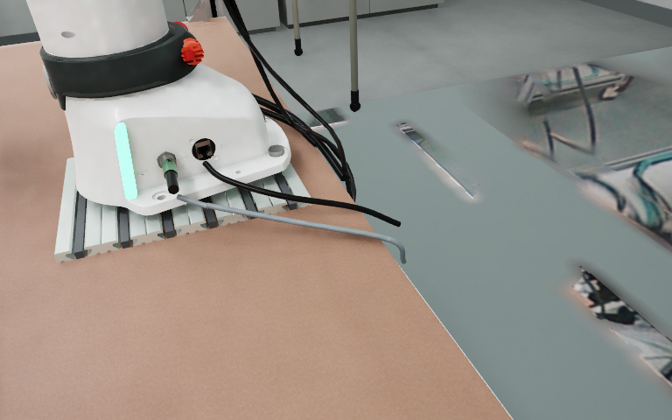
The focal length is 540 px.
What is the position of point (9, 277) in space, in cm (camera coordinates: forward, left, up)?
(47.2, 28.4, -5.9)

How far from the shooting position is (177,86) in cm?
50.0

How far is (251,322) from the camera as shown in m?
0.416

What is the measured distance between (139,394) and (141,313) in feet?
0.260

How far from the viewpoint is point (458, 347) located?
0.381 meters

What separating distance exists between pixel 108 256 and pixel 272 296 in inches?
6.53

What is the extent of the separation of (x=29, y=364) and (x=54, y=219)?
19.6 cm

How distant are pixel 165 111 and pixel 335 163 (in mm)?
202

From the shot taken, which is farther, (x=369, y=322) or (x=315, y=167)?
(x=315, y=167)

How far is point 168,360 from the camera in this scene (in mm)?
388

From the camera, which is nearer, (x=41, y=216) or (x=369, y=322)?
(x=369, y=322)

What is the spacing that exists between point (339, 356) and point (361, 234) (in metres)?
0.133

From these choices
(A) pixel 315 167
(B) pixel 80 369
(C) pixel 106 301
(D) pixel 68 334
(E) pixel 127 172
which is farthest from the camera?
(A) pixel 315 167

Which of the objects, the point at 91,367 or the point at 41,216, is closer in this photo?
the point at 91,367

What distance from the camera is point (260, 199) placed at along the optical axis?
0.540 meters

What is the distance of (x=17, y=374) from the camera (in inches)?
15.11

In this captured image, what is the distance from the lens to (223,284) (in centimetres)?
45.3

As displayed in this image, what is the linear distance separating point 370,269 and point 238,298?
0.112 meters

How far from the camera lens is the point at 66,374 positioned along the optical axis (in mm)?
381

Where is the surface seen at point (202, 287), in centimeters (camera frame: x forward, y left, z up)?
(45.1, 11.1, -6.4)

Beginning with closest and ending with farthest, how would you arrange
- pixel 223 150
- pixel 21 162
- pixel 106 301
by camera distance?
pixel 106 301 < pixel 223 150 < pixel 21 162

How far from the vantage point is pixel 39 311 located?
436 millimetres

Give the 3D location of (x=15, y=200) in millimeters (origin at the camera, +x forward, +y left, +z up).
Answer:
(579, 342, 10)
